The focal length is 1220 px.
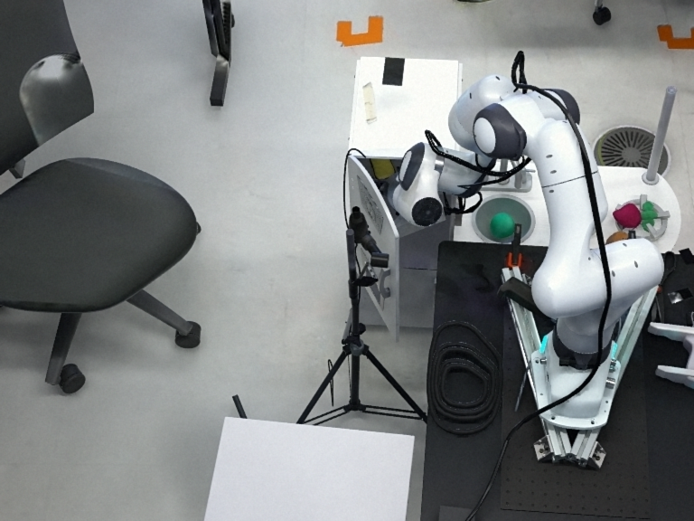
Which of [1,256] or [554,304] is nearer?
[554,304]

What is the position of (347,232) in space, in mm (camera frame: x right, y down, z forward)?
(1, -62, 2650)

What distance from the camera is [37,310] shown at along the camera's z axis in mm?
3060

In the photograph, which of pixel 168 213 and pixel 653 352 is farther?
pixel 168 213

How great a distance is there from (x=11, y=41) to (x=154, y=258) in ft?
2.08

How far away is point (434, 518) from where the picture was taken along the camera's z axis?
8.140 feet

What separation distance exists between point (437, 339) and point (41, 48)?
1241 millimetres

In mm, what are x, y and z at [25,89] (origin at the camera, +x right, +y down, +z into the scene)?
(-816, -433, 3111)

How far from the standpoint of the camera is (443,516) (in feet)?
8.02

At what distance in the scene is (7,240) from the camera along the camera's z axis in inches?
123.90

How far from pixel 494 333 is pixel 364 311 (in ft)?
2.48

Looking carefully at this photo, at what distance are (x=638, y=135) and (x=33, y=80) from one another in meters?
1.88

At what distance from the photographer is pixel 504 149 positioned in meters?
2.29

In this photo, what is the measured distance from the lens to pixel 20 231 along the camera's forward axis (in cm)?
316.1

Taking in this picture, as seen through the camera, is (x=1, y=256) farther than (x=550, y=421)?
Yes

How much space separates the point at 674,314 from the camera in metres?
2.72

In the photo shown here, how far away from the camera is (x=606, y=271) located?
2.24 metres
